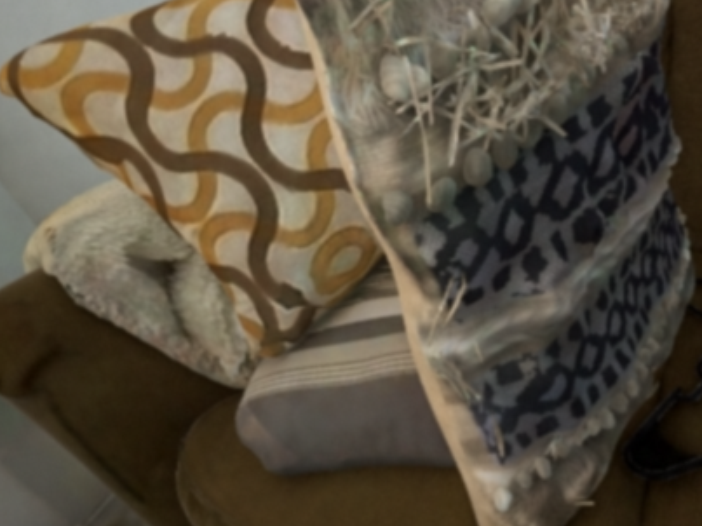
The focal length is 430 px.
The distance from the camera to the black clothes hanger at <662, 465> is 341 millimeters.
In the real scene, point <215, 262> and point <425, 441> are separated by 287 millimeters, point to point.
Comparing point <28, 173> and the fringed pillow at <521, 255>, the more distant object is point <28, 173>.
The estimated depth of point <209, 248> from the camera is 482 millimeters.
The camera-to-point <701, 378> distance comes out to 396 millimeters.
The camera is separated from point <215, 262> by 487 millimeters.
